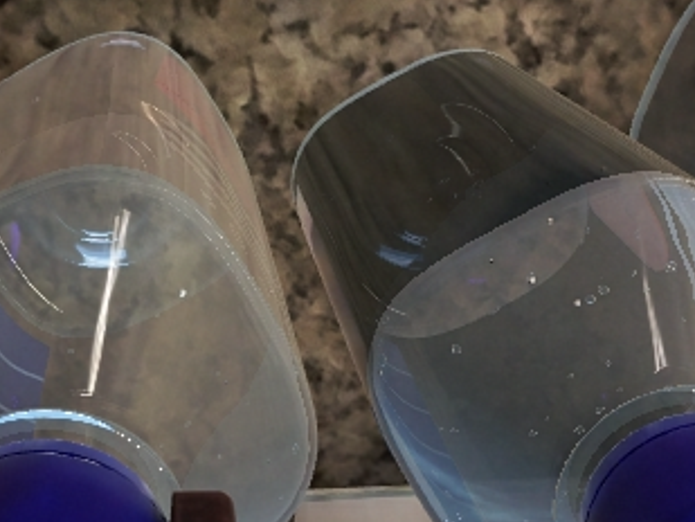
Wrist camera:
pixel (432, 37) → the water bottle at (453, 307) length: 13.6cm
pixel (307, 264) → pixel (655, 448) length: 17.1cm
pixel (25, 7) → pixel (329, 444) length: 14.0cm
distance camera to the water bottle at (453, 307): 18.8cm
camera-to-pixel (655, 448) distance: 16.1cm
pixel (432, 37) depth from viewpoint: 31.0cm
pixel (307, 264) depth (from camera): 32.4cm
pixel (329, 444) depth value: 34.1cm
